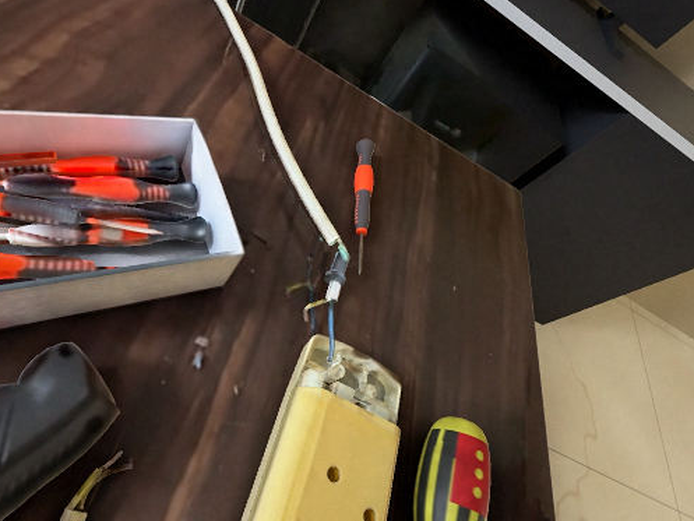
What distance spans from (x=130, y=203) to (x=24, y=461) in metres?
0.13

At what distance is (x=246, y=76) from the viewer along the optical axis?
1.021ft

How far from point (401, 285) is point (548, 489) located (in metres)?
0.16

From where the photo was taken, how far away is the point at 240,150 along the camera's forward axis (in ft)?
0.89

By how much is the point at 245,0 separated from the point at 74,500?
71.2 centimetres

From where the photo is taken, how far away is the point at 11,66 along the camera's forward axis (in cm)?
21.0

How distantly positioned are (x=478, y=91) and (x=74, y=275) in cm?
68.7

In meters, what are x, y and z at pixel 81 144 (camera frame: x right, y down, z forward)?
(-0.135, -0.059, 0.188)

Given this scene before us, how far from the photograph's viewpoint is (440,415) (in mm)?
253

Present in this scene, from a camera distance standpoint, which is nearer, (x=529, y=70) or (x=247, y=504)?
(x=247, y=504)

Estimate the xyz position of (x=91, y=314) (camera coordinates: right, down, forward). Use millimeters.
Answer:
(-121, 25, 172)

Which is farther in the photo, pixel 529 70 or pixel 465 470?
pixel 529 70

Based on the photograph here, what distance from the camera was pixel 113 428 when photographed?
155 millimetres

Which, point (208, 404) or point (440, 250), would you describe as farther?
point (440, 250)

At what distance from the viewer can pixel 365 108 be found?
0.37 metres

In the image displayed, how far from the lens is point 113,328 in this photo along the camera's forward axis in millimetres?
174

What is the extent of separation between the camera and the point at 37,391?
121 mm

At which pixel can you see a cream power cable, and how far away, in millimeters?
[327,231], 245 millimeters
